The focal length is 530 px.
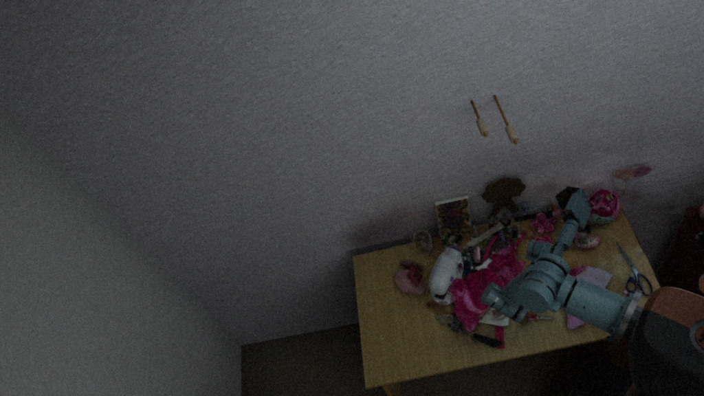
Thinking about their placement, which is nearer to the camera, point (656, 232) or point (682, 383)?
point (682, 383)

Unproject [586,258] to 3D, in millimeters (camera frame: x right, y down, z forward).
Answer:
(891, 228, 2017)

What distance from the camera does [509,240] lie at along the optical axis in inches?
83.16

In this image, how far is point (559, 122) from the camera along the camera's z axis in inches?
71.99

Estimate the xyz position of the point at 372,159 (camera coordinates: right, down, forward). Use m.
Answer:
(0.072, -0.135, 1.884)

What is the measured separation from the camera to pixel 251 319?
2721 mm

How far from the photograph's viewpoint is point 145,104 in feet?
5.250

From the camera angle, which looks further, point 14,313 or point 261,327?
point 261,327

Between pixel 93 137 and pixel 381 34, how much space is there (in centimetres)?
96.3

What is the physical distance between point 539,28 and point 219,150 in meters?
1.064

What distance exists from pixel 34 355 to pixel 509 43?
159.1cm

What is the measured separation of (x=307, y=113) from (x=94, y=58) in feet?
2.043

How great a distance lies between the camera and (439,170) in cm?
196.4

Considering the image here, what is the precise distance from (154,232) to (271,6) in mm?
1098

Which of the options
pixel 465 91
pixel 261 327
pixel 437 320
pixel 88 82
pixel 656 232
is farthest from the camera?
pixel 261 327

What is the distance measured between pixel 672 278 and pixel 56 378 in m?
2.483

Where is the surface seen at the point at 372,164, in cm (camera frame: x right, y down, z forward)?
(7.3, -11.9, 190.3)

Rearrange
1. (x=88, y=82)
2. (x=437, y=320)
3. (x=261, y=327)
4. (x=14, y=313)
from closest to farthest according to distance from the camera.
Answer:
(x=14, y=313) < (x=88, y=82) < (x=437, y=320) < (x=261, y=327)

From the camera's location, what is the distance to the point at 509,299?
1660 millimetres

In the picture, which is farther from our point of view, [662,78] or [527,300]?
[662,78]

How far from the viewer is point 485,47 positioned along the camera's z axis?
1.558m

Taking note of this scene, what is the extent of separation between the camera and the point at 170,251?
2195 mm

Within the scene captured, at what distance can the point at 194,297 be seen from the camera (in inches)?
98.38
